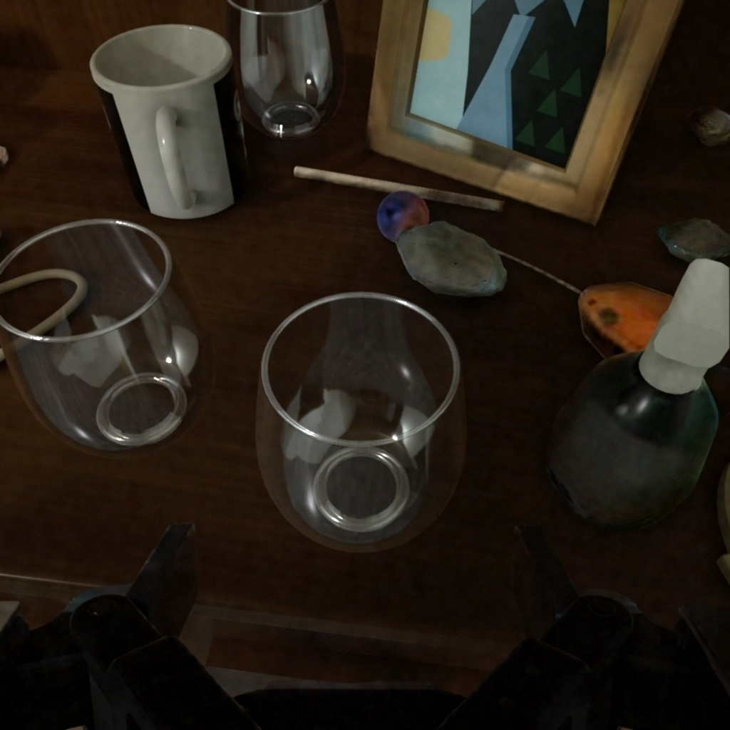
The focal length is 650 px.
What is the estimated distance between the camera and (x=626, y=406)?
0.813 ft

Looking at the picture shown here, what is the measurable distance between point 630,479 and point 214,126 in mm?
295

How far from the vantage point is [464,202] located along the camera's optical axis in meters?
0.43

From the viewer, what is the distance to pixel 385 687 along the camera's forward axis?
0.368 feet

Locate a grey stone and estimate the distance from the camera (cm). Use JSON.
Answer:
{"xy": [456, 249], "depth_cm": 33.7}

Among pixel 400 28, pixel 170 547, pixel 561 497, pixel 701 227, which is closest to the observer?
pixel 170 547

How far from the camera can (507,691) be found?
3.98 inches

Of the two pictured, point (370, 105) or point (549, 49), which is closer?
point (549, 49)

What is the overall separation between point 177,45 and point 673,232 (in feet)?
1.06

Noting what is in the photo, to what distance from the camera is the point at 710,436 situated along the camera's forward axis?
0.25 metres

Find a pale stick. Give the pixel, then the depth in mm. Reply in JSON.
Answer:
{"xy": [369, 184], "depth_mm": 438}

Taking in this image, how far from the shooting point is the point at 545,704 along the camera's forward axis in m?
0.10

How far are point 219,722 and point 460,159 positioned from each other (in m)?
0.40

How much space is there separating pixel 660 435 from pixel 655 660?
0.14 meters

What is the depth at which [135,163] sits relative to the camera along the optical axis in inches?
15.47

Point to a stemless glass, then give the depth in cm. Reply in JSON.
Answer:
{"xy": [326, 438], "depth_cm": 20.6}

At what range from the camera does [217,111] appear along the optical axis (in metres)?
0.38

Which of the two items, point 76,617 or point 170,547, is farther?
point 170,547

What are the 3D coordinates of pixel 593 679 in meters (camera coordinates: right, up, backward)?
(0.039, -0.054, -0.111)

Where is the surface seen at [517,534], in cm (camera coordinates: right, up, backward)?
(4.0, -4.4, -16.8)

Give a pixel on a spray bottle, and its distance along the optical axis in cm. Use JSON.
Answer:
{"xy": [653, 433], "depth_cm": 24.4}

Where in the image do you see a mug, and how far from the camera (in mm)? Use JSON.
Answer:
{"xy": [153, 95], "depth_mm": 352}
